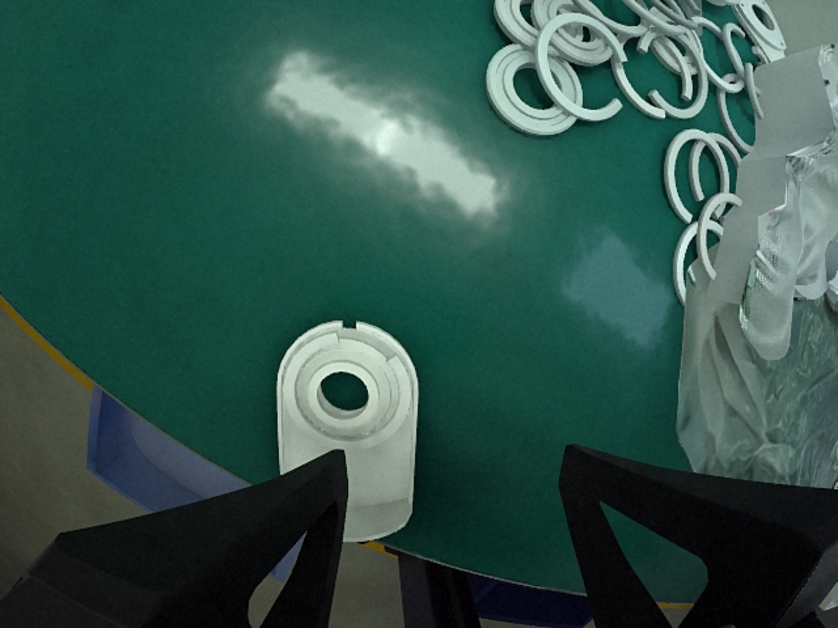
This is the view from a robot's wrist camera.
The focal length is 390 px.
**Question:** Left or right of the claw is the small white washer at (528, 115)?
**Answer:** right

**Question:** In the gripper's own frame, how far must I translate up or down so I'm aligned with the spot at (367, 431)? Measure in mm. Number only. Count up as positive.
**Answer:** -15

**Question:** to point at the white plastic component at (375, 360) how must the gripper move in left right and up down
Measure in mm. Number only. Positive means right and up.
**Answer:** [-26, +14]

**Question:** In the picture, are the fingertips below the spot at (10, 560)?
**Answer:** no

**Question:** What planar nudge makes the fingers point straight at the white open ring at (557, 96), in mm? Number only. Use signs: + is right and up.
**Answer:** [+43, +116]

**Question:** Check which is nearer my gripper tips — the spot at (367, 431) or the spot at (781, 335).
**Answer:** spot at (367, 431)

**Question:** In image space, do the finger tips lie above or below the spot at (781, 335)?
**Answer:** below

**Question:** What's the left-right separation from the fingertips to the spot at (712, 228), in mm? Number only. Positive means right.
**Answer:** +135

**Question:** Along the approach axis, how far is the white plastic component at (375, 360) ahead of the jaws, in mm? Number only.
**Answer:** 48

